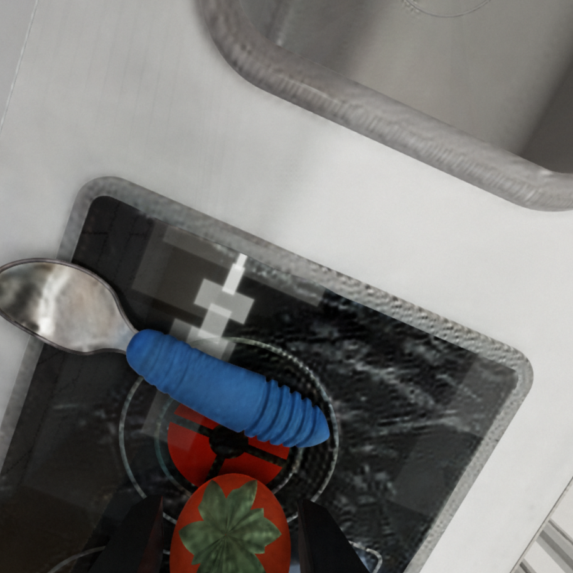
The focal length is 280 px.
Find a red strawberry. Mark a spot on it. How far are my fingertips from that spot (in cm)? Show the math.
Where the fingertips would meet: at (233, 512), depth ~ 10.6 cm
Red strawberry: at (245, 540), depth ~ 8.8 cm
Ahead = object depth - fingertip depth = 8.8 - 10.6 = -1.8 cm
Right of the fingertips ~ 0.5 cm
Down from the fingertips ~ -0.7 cm
Distance = sqrt(ahead**2 + right**2 + down**2) = sqrt((-1.8)**2 + 0.5**2 + (-0.7)**2) = 2.0 cm
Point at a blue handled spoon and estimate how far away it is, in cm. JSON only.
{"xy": [189, 375], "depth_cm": 9.6}
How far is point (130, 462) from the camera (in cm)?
11.7
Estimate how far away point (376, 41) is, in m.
0.146
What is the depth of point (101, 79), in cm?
10.1
